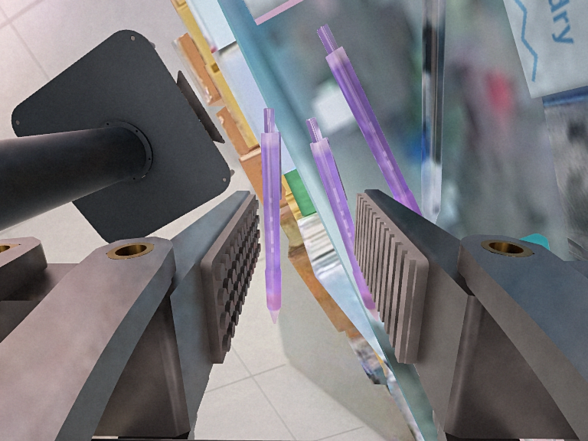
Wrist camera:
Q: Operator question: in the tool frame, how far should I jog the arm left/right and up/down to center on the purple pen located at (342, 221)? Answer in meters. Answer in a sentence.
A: The alignment correction needed for the purple pen located at (342, 221) in the end effector's frame is 0.023 meters right and 0.024 meters down.
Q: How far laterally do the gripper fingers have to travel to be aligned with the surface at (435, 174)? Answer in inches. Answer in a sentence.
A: Laterally, the surface at (435, 174) lies away from the gripper tips by 2.9 inches right.
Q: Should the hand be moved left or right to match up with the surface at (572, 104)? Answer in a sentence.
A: With the gripper as reference, the surface at (572, 104) sits to the right.
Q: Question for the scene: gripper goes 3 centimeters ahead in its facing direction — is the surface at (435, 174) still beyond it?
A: yes
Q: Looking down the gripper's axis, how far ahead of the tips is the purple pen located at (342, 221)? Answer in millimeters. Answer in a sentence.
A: The forward offset of the purple pen located at (342, 221) from the gripper's fingertips along the gripper's pointing direction is 79 millimeters.
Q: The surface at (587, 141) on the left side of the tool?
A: no
